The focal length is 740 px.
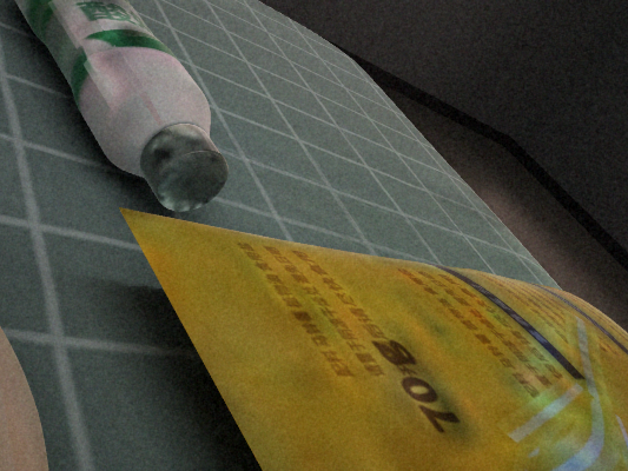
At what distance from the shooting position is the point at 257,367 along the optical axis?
0.151 metres

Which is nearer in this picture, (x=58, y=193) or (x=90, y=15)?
(x=58, y=193)

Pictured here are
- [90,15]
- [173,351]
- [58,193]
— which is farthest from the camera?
[90,15]

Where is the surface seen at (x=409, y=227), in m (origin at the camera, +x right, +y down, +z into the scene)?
(0.046, -0.004, 0.352)

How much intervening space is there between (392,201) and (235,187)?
0.116 meters

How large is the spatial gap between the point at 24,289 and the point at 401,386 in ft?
0.288

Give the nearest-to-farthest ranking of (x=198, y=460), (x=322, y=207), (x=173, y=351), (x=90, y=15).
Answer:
1. (x=198, y=460)
2. (x=173, y=351)
3. (x=90, y=15)
4. (x=322, y=207)

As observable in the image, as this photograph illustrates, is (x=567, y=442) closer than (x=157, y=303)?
Yes

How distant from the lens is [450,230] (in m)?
0.387

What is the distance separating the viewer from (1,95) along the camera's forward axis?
229 millimetres

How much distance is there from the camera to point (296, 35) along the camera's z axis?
538 millimetres

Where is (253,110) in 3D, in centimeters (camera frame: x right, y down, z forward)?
(-2.9, -6.0, 35.5)

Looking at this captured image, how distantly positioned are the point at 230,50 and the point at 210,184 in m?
0.212

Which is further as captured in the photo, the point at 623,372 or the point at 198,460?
the point at 623,372

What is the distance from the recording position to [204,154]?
0.690ft

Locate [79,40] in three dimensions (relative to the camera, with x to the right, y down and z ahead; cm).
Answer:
(-7.5, -6.2, 23.7)

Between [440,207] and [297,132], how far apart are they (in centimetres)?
9.5

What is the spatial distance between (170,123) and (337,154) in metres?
0.169

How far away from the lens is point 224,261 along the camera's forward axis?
6.88 inches

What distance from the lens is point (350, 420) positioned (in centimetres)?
15.0

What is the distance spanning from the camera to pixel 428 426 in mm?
156

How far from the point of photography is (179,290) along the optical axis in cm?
16.0
